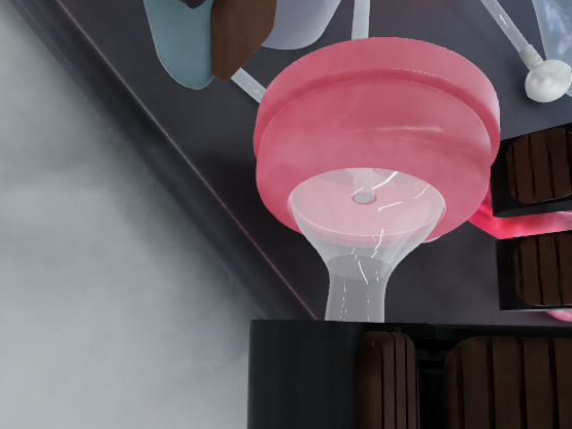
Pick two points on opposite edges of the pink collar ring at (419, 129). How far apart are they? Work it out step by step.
True size ≈ 5.6 cm
Edge pixels: (276, 77), (456, 226)
Size in pixels = sqrt((456 - 276)^2 + (226 - 77)^2) = 234 px
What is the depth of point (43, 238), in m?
0.117
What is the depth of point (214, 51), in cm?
8.7
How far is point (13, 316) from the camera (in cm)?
10.8
